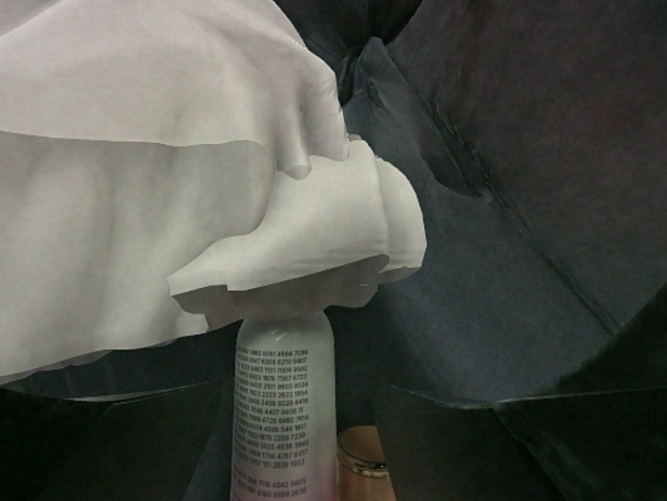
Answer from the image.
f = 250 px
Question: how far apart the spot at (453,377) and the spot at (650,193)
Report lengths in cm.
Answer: 11.0 cm

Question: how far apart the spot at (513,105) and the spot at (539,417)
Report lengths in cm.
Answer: 13.4 cm

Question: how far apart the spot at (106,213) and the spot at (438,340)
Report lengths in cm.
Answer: 13.3 cm

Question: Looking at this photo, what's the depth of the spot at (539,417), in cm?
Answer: 3.4 cm

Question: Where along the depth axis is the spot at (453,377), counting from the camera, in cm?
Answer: 11.7 cm

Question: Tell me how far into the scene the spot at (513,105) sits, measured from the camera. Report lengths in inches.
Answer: 4.8 in

